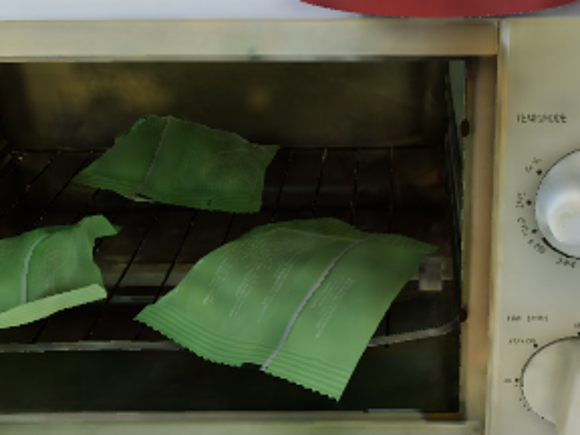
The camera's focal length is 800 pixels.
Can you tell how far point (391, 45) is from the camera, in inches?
Estimated at 9.8 inches.
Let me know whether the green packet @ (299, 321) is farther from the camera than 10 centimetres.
yep
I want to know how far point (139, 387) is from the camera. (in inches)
Around 14.5 inches.
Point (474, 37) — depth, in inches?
Point (474, 37) sits about 9.6 inches away.
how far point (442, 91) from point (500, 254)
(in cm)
Looks like 20.5 centimetres.
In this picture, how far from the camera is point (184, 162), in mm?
It's about 404 millimetres away.
